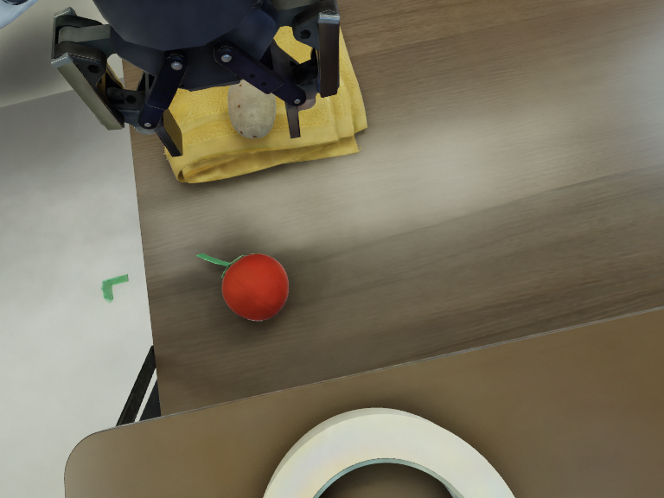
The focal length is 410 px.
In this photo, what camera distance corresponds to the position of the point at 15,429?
953 millimetres

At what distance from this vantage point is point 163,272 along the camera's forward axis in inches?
13.65

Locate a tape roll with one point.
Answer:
(345, 437)

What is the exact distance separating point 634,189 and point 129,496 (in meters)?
0.435

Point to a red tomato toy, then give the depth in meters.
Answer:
[267,294], 0.297 meters

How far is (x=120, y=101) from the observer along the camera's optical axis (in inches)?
9.35

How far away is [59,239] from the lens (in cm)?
108.7

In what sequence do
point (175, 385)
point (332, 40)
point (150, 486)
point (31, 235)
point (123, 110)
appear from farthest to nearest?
point (31, 235)
point (175, 385)
point (123, 110)
point (332, 40)
point (150, 486)

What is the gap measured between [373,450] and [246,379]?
6.90 inches

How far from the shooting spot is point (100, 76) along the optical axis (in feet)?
0.665

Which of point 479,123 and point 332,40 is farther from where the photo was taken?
point 479,123

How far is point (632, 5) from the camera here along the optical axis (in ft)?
1.425

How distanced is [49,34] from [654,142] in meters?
1.612

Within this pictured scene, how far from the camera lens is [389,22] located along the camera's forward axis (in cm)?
42.4

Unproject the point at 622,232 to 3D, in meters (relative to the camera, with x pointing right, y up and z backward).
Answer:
(0.241, 0.014, -0.368)

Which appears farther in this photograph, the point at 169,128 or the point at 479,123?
the point at 479,123

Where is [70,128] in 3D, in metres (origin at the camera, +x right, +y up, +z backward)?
(-0.788, 0.363, -1.181)

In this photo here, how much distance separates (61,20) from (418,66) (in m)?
0.313

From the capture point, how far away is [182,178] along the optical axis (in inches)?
14.35
